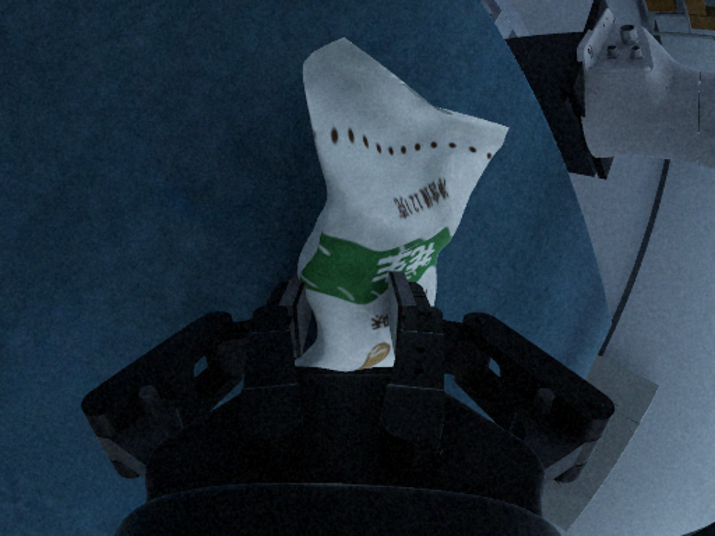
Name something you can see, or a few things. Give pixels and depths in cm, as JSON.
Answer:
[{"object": "white snack bag", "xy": [415, 197], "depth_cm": 14.4}]

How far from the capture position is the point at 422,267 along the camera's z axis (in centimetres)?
17.6

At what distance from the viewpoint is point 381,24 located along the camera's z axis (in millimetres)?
184

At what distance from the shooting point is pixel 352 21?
0.572 ft

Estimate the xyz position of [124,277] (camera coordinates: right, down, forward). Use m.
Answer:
(-0.115, 0.004, 0.153)

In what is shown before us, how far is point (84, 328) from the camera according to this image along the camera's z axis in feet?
0.478

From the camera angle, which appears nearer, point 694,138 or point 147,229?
point 147,229

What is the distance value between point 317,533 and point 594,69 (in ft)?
1.479

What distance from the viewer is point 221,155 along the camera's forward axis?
163 millimetres

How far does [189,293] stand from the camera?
174mm

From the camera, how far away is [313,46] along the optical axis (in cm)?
16.9

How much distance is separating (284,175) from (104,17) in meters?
0.127

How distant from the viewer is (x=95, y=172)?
0.131 metres

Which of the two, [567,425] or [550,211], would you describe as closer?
[567,425]

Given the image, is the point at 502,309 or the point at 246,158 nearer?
the point at 246,158

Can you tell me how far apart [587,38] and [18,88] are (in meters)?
0.500

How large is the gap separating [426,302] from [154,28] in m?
0.174

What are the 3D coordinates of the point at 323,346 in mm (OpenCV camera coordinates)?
(-15, 34, 152)
